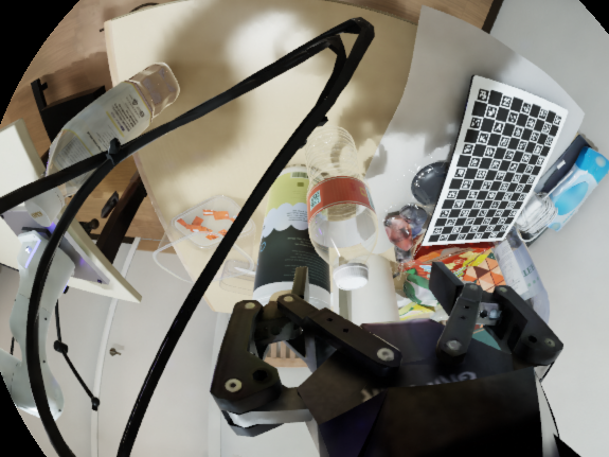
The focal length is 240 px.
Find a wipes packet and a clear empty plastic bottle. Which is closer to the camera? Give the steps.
Wipes packet: at (576, 182), depth ≈ 28.9 cm
Clear empty plastic bottle: at (334, 215), depth ≈ 19.5 cm
Comparison: 19.5 < 28.9
Closer to the camera: clear empty plastic bottle
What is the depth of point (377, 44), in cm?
19.1
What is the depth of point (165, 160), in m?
0.294
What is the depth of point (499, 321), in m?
0.112
